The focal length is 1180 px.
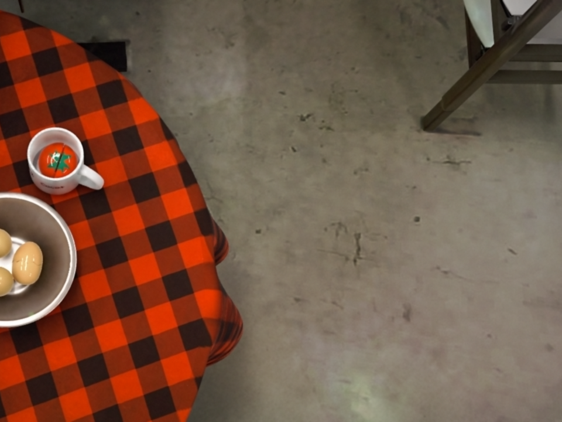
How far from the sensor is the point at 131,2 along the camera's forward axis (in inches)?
105.52

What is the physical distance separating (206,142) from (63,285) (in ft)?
3.182

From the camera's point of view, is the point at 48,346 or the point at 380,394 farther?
the point at 380,394

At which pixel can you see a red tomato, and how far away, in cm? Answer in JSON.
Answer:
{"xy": [44, 165], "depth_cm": 177.8}

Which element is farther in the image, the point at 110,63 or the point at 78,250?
the point at 110,63

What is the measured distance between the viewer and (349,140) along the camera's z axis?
2701 millimetres

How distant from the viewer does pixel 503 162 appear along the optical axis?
2754 mm

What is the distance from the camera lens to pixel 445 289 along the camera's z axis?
2668 millimetres

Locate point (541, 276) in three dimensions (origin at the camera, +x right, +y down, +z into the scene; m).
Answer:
(0.599, 0.152, 2.712)

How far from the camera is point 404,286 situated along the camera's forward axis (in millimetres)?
2653

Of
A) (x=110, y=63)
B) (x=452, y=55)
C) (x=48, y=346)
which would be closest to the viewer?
(x=48, y=346)

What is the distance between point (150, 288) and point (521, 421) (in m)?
1.156

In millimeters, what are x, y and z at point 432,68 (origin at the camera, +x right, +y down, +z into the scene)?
(358, -334, 2771)

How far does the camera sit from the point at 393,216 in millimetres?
2682

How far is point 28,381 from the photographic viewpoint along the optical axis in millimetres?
1760

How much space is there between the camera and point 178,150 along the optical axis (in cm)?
186.9

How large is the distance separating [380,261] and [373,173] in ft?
0.668

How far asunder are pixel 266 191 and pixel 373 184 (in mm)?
249
